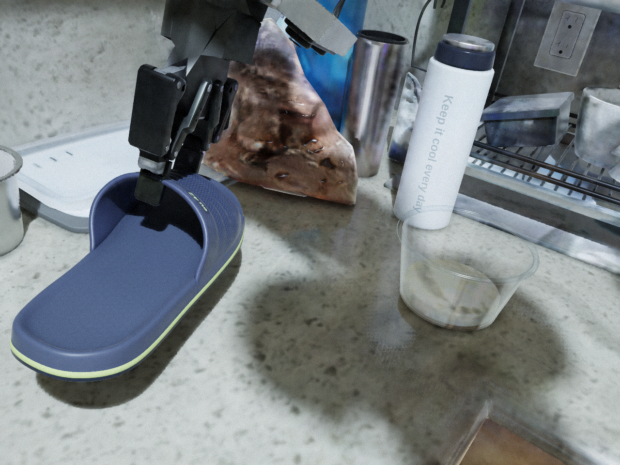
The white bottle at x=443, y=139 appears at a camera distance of 24.6in.
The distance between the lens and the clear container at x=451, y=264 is 23.2in.
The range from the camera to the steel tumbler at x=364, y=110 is 29.2in.
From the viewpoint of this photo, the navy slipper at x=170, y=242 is 18.3in away.
